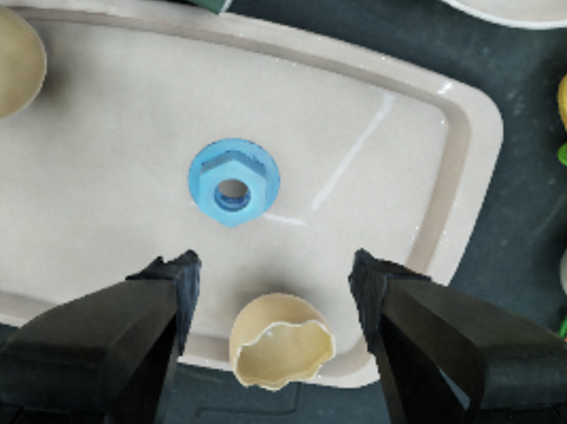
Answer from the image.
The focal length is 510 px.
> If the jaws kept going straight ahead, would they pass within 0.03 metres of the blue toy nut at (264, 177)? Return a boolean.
True
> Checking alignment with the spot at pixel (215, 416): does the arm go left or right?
Left
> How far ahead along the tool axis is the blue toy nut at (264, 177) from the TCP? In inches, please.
Approx. 1.4 inches
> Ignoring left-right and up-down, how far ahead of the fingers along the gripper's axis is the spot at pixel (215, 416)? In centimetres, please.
Approx. 5.0 centimetres
